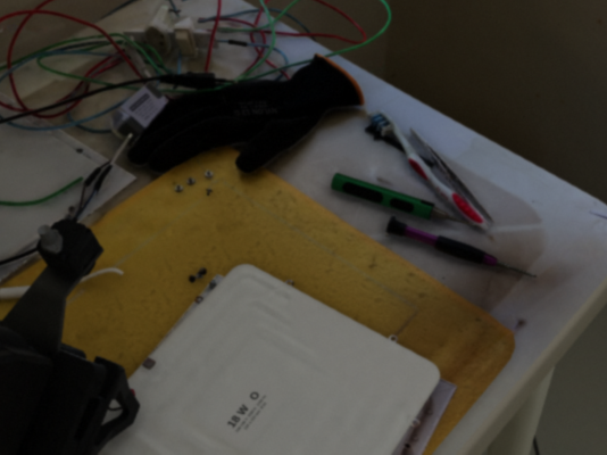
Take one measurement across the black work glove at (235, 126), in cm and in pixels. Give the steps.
True size ≈ 23.0 cm
Edge pixels: (129, 159), (361, 89)
Apparent size = √((361 - 129)² + (159 - 89)²) = 242 px
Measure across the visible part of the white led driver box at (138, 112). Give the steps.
True size ≈ 6.1 cm
Edge pixels: (116, 135), (160, 91)
Apparent size = √((160 - 116)² + (135 - 91)²) = 62 px
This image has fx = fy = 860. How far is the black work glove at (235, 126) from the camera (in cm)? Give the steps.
Distance = focal length · true size / apparent size = 860 · 23.0 / 242 = 81.7 cm
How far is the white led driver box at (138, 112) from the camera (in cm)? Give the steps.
Distance = focal length · true size / apparent size = 860 · 6.1 / 62 = 84.6 cm
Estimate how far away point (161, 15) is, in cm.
90.0
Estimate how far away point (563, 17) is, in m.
1.453
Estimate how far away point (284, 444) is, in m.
0.606
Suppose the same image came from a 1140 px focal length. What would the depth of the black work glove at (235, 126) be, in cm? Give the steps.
Distance = focal length · true size / apparent size = 1140 · 23.0 / 242 = 108.3 cm
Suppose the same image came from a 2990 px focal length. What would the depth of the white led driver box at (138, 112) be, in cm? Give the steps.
Distance = focal length · true size / apparent size = 2990 · 6.1 / 62 = 294.2 cm
